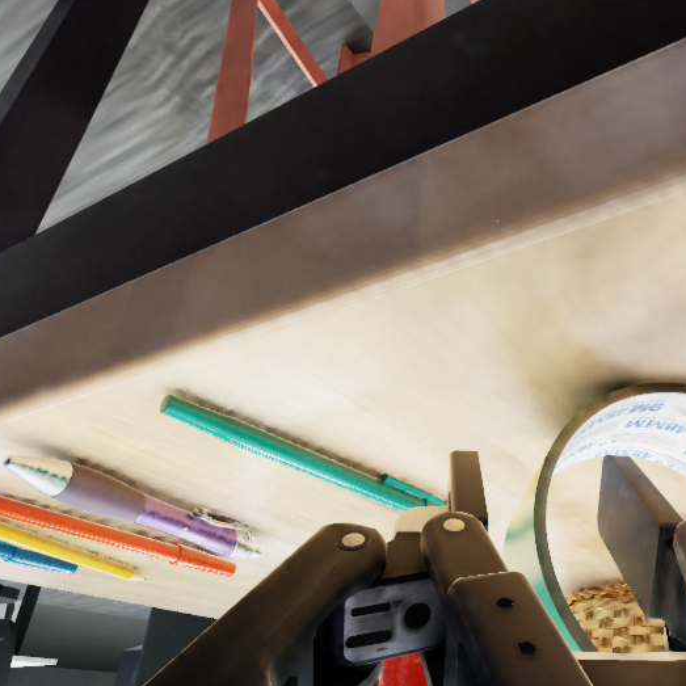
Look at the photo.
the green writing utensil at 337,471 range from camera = 22.9 centimetres
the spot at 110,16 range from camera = 58.3 centimetres
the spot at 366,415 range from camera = 20.0 centimetres
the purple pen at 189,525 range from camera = 29.2 centimetres
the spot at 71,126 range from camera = 52.5 centimetres
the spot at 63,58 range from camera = 53.4 centimetres
